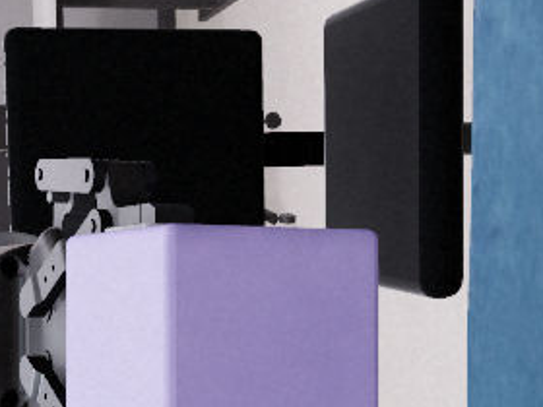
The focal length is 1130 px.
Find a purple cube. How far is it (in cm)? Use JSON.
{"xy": [165, 307], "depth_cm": 29.5}
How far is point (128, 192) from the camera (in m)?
0.39
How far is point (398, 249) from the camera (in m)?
1.58
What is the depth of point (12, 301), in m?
0.45
